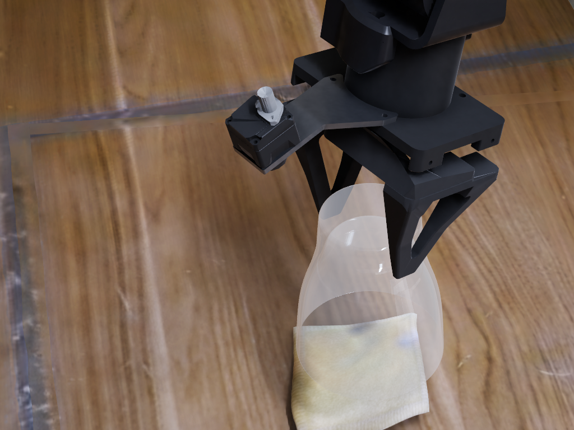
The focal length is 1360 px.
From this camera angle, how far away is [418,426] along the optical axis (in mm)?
850

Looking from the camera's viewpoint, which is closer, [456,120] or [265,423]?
[456,120]

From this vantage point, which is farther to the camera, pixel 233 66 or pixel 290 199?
pixel 233 66

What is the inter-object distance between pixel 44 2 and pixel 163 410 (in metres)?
0.471

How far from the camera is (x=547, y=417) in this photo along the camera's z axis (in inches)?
33.52

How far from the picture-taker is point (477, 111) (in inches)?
27.86

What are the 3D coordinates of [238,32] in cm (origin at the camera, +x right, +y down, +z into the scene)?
(-4.1, -15.4, 115.1)

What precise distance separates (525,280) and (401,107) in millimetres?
287

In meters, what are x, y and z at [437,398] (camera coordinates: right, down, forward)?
(0.095, 0.117, 0.865)

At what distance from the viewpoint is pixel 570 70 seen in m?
1.100

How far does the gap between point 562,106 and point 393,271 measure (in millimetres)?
378

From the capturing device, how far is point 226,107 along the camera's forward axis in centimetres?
108.0

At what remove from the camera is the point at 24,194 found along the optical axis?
101.5cm

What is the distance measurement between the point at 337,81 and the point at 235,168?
1.079 ft

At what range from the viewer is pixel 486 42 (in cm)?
113.0

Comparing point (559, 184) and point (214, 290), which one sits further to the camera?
point (559, 184)

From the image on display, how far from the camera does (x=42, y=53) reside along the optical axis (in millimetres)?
1139
